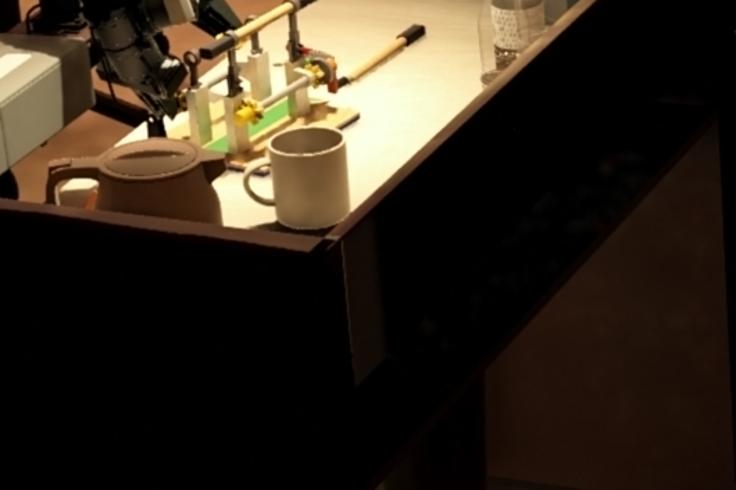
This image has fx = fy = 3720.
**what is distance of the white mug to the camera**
approximately 417 cm

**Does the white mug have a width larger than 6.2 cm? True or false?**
true

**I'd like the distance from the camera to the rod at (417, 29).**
approximately 474 cm

